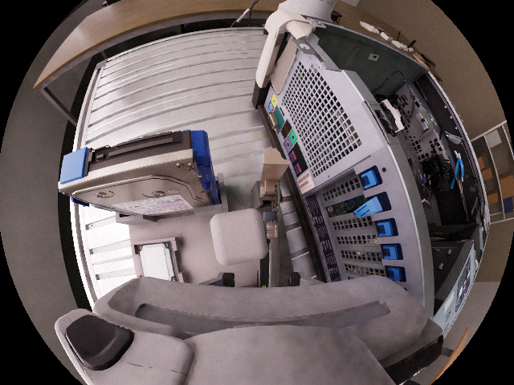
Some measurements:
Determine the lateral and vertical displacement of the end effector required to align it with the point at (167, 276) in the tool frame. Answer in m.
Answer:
It's 0.115 metres to the left and 0.017 metres down.
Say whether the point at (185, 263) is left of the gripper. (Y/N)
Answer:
Y
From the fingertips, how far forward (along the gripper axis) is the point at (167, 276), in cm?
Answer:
It's 2.3 centimetres.
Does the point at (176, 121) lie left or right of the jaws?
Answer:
That's left.
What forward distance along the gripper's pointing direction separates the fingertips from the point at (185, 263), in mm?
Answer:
42 millimetres or so.
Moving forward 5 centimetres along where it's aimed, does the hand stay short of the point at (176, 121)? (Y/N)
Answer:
Y
